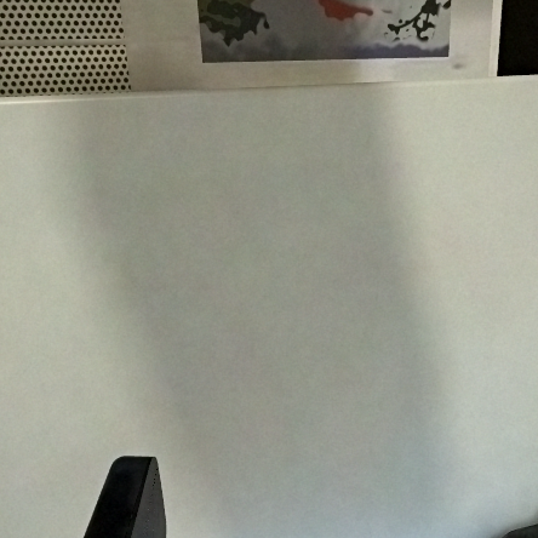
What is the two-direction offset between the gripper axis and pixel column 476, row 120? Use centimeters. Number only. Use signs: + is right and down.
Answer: [+8.4, -2.9]
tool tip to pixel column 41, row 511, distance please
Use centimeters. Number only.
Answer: 21.8
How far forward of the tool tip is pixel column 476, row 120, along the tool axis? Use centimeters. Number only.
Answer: 21.3
